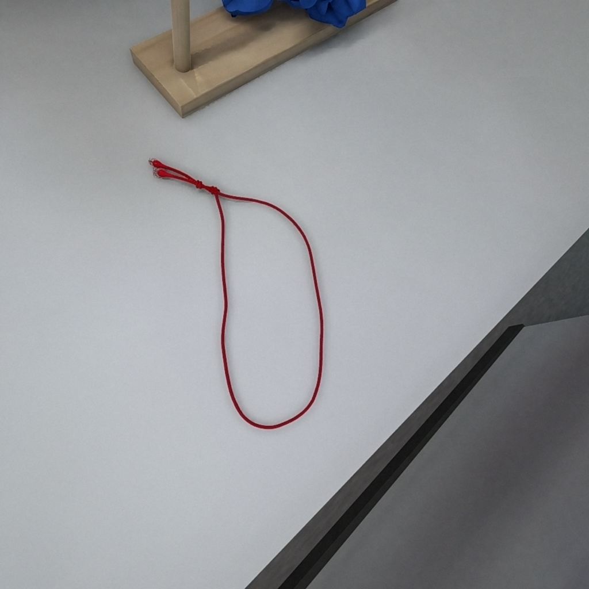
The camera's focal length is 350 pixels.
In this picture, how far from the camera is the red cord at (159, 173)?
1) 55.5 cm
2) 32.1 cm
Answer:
2) 32.1 cm
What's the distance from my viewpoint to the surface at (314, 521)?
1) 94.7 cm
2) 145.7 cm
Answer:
1) 94.7 cm
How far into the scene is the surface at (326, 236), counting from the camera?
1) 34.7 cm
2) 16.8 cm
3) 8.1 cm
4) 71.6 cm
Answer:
1) 34.7 cm
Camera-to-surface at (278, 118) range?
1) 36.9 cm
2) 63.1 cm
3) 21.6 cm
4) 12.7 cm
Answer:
1) 36.9 cm
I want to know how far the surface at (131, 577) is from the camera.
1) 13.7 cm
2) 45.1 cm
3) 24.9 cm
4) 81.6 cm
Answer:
3) 24.9 cm
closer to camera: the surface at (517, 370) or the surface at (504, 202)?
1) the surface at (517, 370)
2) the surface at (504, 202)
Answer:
2) the surface at (504, 202)
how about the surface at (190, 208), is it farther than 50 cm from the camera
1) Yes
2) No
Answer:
2) No
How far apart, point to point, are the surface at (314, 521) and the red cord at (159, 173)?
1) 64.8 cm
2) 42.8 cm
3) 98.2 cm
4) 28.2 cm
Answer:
3) 98.2 cm
